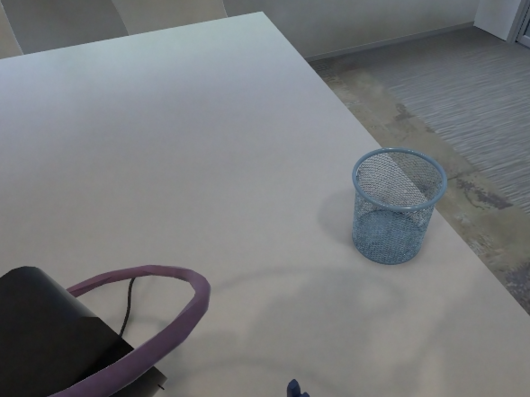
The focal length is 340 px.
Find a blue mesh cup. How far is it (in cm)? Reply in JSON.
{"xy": [374, 236], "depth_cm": 39.4}
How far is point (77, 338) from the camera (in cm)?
10.4
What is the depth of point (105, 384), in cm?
7.3
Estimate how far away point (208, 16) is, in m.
1.40
